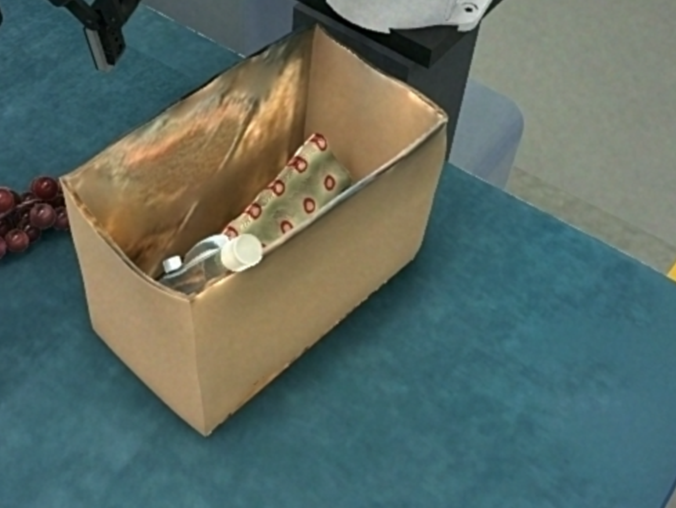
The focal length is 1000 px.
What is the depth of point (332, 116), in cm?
78.1
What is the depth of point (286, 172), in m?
0.727
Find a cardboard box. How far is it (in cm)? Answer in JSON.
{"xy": [237, 126], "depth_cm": 74.4}
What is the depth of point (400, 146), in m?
0.736
